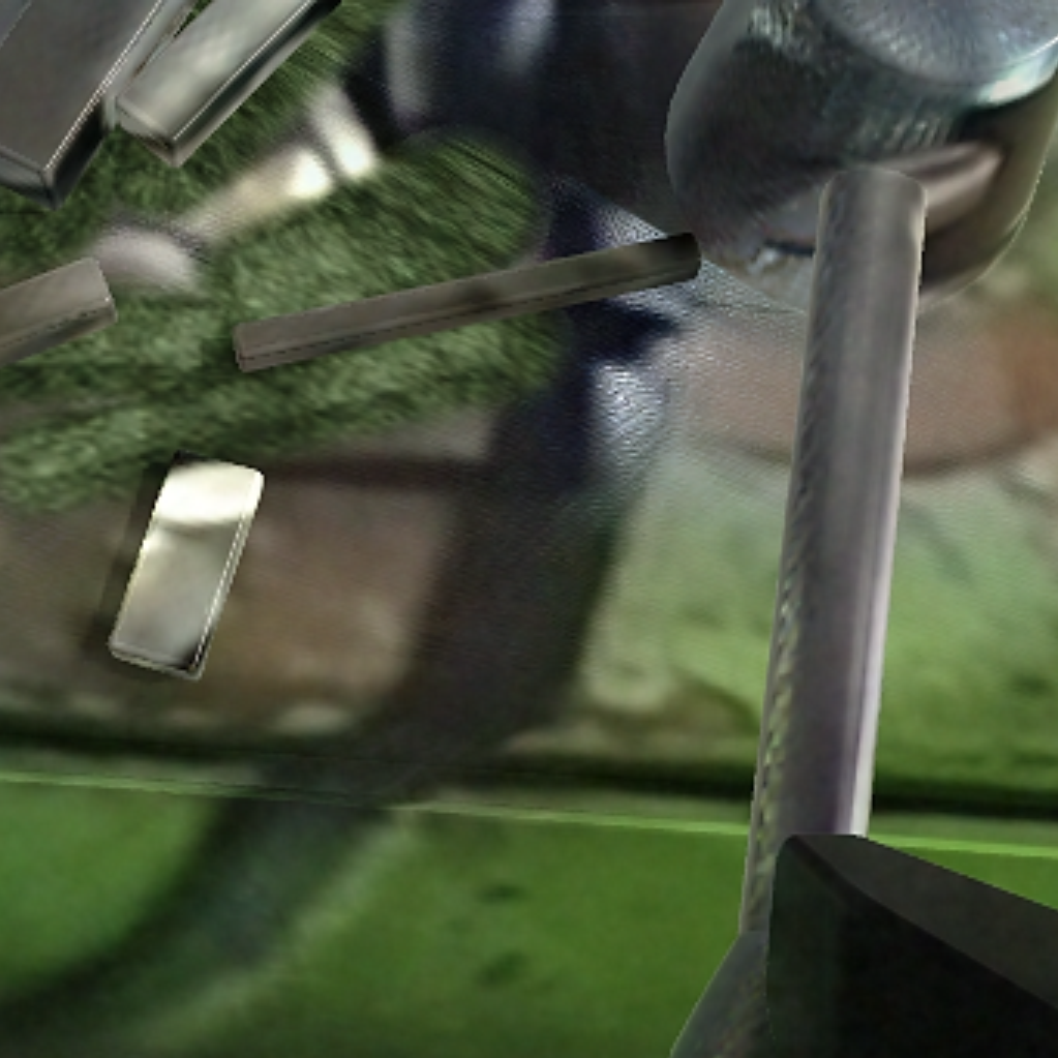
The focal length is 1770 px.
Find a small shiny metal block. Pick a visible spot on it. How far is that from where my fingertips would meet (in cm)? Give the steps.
Where the fingertips would meet: pixel (331, 932), depth ≈ 9.8 cm
Small shiny metal block: pixel (203, 547), depth ≈ 26.3 cm
Forward = object depth - fingertip depth = 26.3 - 9.8 = 16.5 cm
Right of the fingertips ≈ -2.3 cm
Down from the fingertips ≈ -4.0 cm
Total distance = √(forward² + right² + down²) = √(16.5² + (-2.3)² + (-4.0)²) = 17.1 cm
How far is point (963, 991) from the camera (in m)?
0.07
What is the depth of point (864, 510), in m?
0.23
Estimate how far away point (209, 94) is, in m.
0.28
